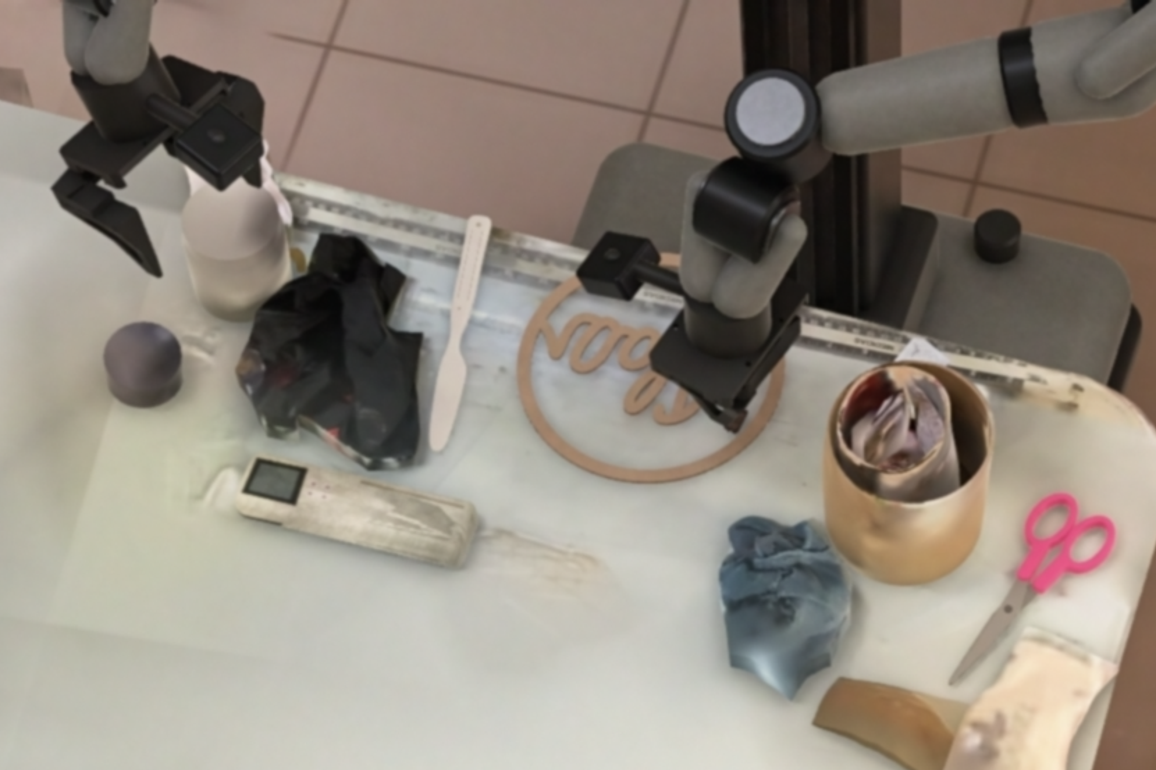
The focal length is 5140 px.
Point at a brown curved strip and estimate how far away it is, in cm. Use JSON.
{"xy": [852, 710], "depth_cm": 340.3}
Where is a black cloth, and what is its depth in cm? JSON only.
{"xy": [301, 348], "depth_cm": 353.3}
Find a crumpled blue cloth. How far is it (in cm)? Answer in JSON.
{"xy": [788, 623], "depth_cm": 341.3}
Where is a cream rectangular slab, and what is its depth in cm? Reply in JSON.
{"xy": [996, 737], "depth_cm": 338.0}
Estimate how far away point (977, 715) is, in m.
3.39
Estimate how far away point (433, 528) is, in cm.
346.9
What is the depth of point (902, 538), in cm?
340.1
